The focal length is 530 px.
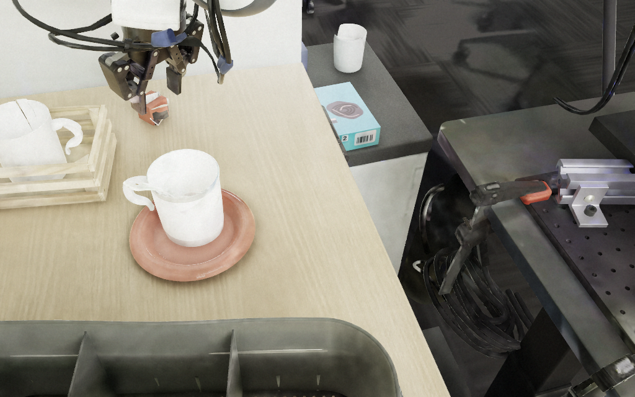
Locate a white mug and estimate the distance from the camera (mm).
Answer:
[181,214], 538 mm

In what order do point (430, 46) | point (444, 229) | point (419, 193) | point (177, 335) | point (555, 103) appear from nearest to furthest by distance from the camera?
point (177, 335) → point (444, 229) → point (419, 193) → point (555, 103) → point (430, 46)

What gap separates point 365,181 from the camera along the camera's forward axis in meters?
1.08

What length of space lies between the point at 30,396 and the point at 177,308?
0.500 ft

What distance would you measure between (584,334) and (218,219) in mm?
414

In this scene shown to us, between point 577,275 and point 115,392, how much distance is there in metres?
0.51

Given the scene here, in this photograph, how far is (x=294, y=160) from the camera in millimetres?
687

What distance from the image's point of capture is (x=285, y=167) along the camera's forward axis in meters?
0.68

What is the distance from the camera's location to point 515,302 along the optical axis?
35.49 inches

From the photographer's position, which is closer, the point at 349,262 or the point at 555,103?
the point at 349,262

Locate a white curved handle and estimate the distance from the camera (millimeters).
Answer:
(142,187), 489 millimeters

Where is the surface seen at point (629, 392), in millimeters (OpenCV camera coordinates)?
(310, 193, 527)

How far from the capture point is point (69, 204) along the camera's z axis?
0.62 meters

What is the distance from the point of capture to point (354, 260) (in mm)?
578

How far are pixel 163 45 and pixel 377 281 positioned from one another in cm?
31.4

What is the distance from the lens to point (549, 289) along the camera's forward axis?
61.0 centimetres

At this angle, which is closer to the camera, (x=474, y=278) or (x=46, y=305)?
(x=46, y=305)

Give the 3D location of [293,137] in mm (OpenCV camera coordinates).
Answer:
(-33, -83, 718)

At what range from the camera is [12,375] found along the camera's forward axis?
0.39 meters
